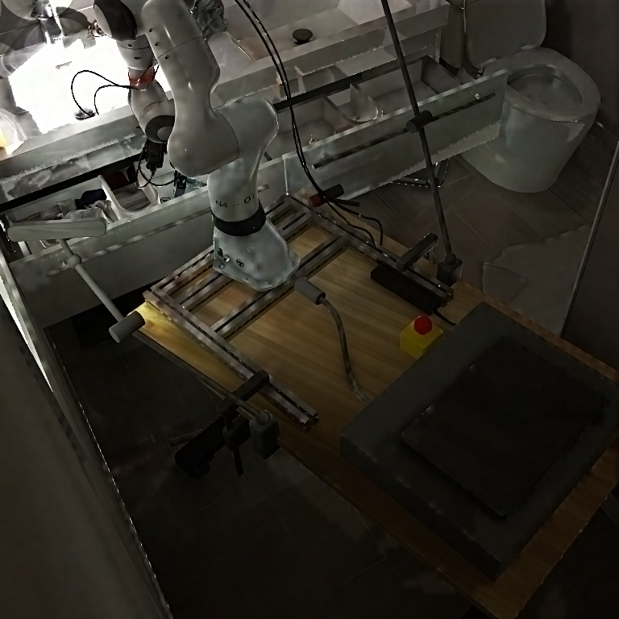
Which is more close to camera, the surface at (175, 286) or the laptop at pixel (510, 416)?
the laptop at pixel (510, 416)
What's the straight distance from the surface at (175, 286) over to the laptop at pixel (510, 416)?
83 centimeters
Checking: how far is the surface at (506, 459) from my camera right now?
142 centimeters
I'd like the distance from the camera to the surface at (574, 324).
201 centimeters
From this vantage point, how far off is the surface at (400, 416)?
152 centimeters
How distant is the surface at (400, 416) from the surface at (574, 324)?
73 centimeters
